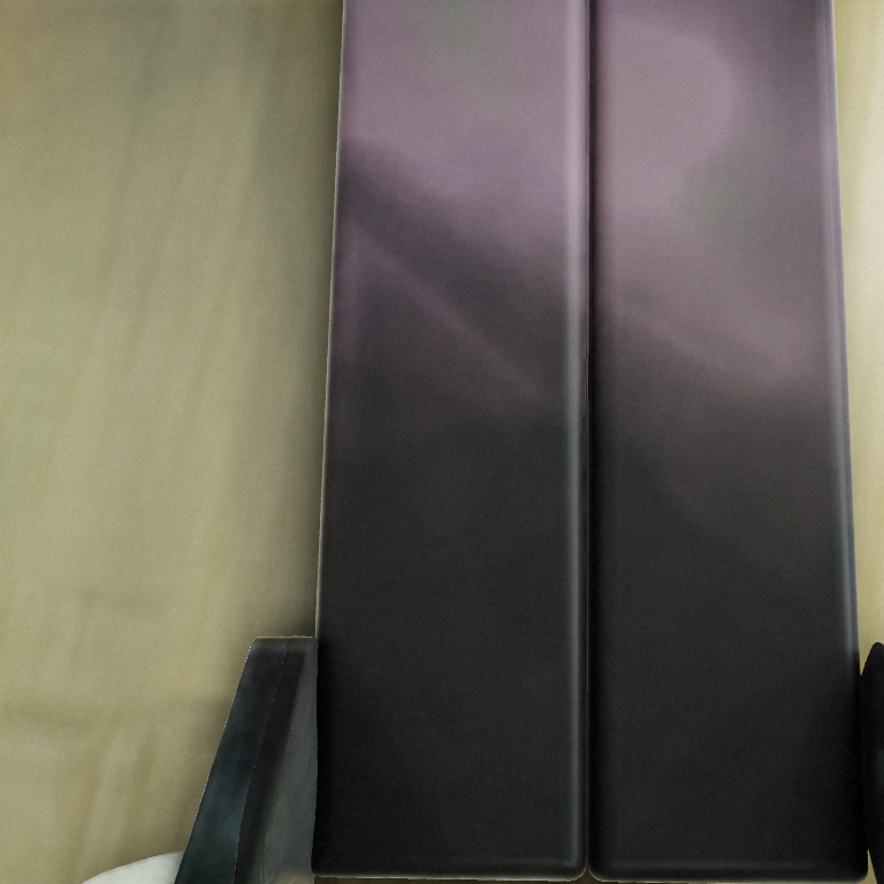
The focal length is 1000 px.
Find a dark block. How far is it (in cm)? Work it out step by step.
Location: (513, 545)
Edges: (323, 442), (851, 442)
Size in pixels = 851 − 323 = 528 px
Actual size ≈ 6.3 cm
Distance from the camera = focal length × actual size ÷ size in pixels = 1000 × 6.3 ÷ 528 = 11.9 cm
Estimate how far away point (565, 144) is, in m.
0.125
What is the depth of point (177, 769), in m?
0.134
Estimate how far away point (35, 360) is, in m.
0.144
